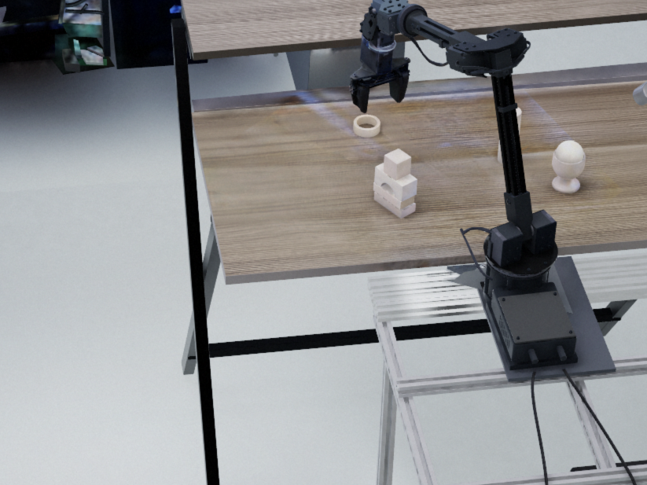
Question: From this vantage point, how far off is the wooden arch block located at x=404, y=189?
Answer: Depth: 3.32 m.

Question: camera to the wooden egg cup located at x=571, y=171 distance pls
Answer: 3.37 m from the camera.

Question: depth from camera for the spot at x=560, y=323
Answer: That's 3.08 m.

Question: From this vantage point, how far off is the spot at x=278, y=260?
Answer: Maybe 3.26 m.

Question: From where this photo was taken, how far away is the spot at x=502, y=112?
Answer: The depth is 3.04 m.

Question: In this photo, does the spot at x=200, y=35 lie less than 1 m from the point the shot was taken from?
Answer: no

